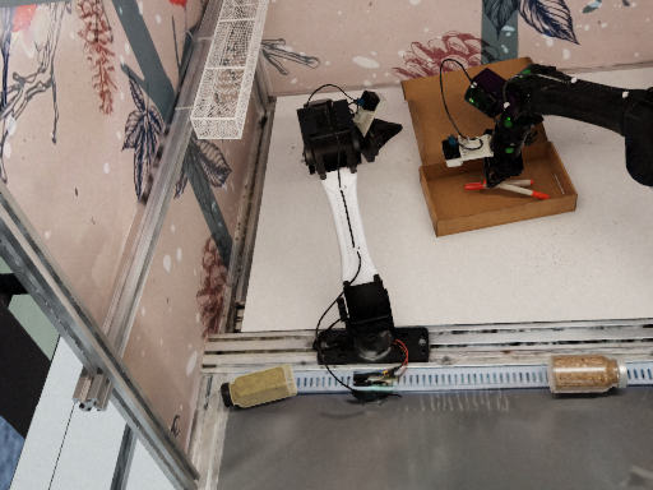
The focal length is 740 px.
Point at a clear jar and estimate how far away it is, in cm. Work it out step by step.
Location: (269, 378)
Edges: (231, 394), (294, 378)
Span in the image = √((294 − 231)² + (394 − 378)²) = 65 px
Actual span ≈ 11.3 cm
Depth = focal length × actual span / span in the image = 740 × 11.3 / 65 = 128.6 cm
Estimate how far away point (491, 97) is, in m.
1.282
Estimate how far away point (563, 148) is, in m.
1.602
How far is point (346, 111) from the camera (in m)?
1.265
